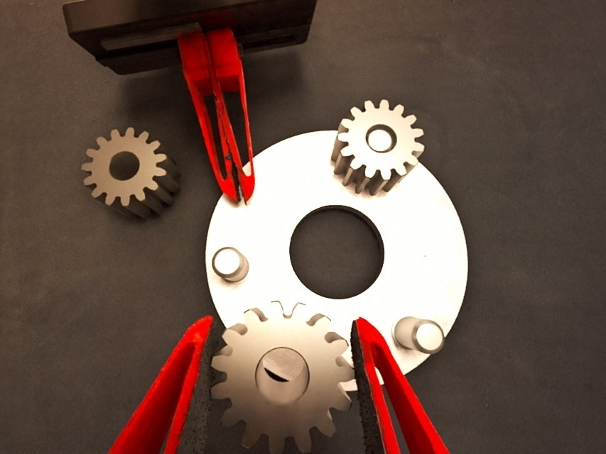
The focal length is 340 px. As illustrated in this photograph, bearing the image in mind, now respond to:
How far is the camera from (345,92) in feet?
0.684

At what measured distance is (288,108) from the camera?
20.5 cm

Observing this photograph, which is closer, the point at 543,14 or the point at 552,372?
the point at 552,372

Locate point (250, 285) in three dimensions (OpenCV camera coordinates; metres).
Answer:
(-0.027, 0.030, 0.173)

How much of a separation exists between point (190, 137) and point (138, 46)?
53 mm

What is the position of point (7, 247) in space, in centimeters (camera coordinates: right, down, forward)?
(-16.2, 1.1, 17.9)

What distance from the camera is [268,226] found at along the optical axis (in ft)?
0.591

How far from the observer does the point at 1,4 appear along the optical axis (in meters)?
0.210

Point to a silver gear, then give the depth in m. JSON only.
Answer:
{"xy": [299, 396], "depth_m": 0.097}

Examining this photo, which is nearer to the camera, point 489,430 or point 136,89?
point 489,430

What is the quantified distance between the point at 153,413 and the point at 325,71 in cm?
19.9

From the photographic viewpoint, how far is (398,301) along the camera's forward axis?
0.576 ft

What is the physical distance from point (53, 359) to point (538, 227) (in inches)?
10.63

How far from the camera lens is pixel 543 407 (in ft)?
0.580

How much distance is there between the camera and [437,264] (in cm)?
18.1

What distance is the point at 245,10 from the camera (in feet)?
0.483

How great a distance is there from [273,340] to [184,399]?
1.13 inches

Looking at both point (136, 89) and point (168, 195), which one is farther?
point (136, 89)
